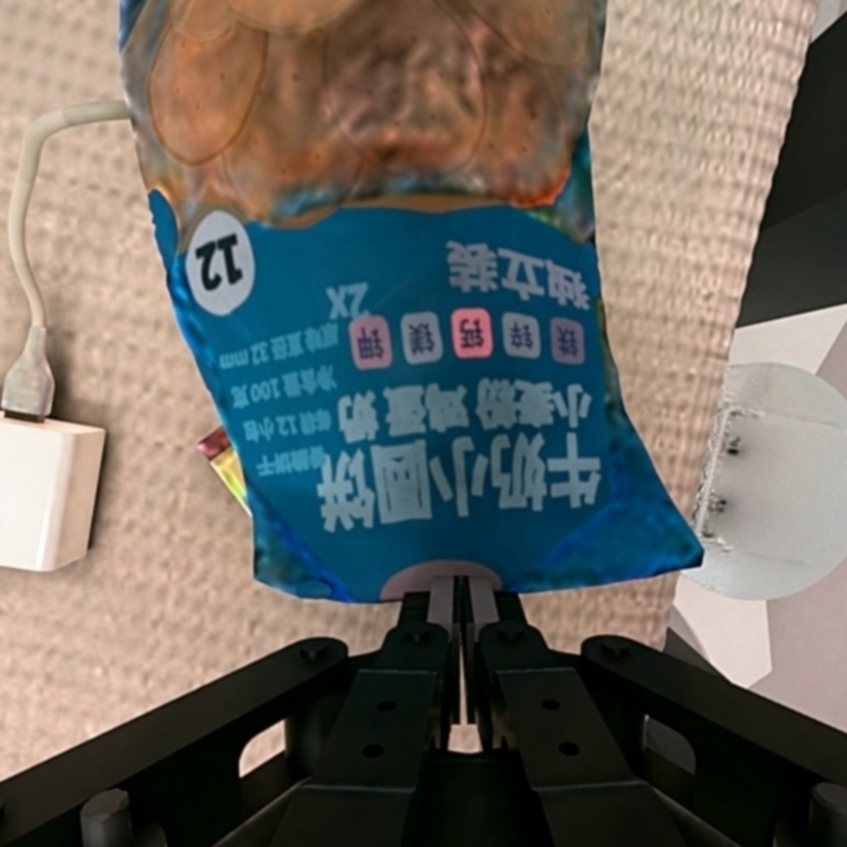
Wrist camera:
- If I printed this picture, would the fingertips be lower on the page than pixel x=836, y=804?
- no
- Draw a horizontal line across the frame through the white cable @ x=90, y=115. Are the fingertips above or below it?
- below
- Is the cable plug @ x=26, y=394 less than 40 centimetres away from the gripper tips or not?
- yes
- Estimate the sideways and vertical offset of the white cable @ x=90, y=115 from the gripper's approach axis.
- left by 9.2 centimetres; up by 12.3 centimetres
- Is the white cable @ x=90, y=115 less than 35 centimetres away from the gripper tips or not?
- yes
